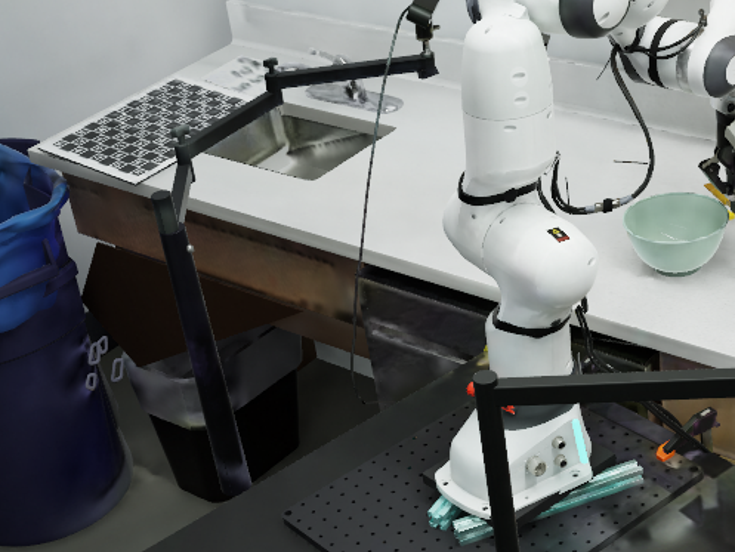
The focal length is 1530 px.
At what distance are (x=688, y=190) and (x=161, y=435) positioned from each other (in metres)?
1.434

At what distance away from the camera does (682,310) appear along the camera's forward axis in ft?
7.650

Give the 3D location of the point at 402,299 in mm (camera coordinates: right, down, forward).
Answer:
(61, 41, 2633)

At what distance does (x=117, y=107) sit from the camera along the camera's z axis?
3.291 m

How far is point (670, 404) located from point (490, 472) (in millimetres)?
839

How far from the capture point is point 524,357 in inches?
77.30

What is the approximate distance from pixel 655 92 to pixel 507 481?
4.685 feet

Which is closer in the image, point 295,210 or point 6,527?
point 295,210

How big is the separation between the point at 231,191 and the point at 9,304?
1.841 feet

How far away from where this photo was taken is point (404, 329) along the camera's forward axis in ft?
8.761

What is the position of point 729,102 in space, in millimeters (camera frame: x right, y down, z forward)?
(520, -249, 2190)

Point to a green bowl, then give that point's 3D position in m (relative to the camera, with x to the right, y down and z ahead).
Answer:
[681, 243], at (0.480, -0.050, 2.333)

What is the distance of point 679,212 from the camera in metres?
2.478

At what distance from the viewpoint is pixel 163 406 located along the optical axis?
3412mm

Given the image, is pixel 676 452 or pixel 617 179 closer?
pixel 676 452

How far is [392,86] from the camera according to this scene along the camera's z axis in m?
3.241

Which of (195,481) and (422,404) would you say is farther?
(195,481)

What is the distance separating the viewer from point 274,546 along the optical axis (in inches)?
82.47
